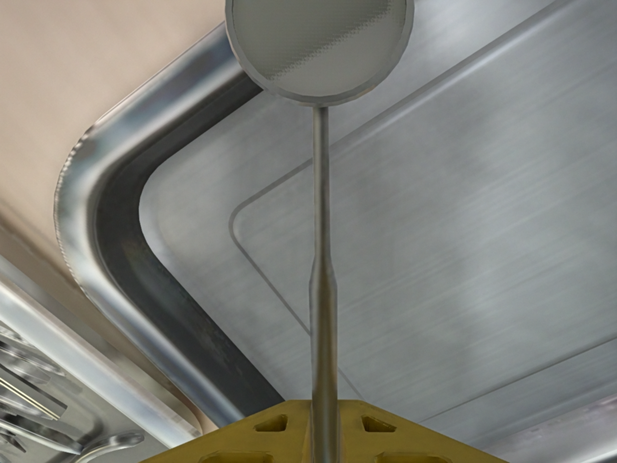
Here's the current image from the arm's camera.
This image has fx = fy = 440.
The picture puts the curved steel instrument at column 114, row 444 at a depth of 177 mm.
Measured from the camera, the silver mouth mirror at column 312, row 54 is 52 mm away.
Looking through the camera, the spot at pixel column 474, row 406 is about 165 mm away.
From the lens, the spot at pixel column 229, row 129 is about 125 mm away.
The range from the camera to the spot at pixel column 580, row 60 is 113 mm.
